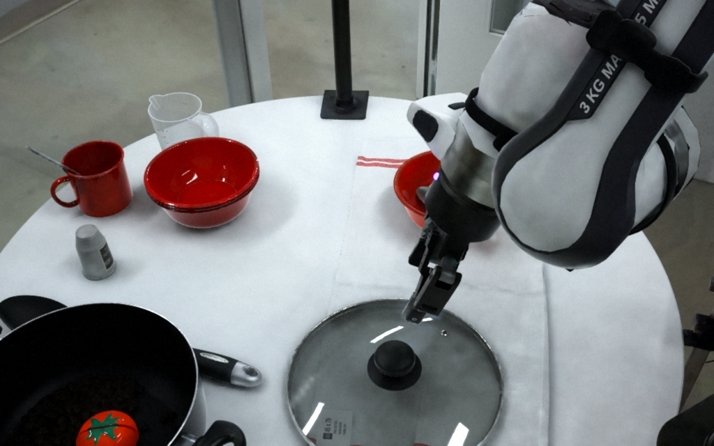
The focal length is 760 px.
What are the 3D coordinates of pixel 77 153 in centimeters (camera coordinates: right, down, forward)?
(-40.9, -10.1, 111.2)

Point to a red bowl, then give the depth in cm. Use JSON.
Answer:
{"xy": [222, 216], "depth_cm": 106.1}

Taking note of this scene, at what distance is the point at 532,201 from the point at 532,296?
49.8cm

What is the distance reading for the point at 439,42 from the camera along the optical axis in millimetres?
2433

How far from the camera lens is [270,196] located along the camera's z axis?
1.141m

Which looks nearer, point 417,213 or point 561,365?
point 561,365

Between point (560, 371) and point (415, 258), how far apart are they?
0.235 metres

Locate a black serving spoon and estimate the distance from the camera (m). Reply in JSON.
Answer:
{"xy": [241, 377], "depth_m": 0.870}

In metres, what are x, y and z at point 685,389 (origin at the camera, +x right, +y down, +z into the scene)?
(0.424, 0.216, 0.983)

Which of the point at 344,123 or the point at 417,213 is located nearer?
the point at 417,213

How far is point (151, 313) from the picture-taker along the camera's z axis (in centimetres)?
83.2

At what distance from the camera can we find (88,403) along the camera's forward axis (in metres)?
0.859

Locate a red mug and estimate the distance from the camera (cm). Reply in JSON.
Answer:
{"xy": [104, 170], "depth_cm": 115.1}

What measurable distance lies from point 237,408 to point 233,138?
0.529 meters

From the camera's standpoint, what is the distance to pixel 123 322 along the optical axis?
86.0cm

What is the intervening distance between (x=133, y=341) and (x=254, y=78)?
0.856 m

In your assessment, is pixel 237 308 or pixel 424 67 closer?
pixel 237 308

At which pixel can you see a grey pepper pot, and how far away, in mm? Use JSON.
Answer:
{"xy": [94, 249], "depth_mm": 987}

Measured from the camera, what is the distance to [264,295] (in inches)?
38.96

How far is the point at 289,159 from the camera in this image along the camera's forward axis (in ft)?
3.958

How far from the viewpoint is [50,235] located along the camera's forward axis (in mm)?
1087
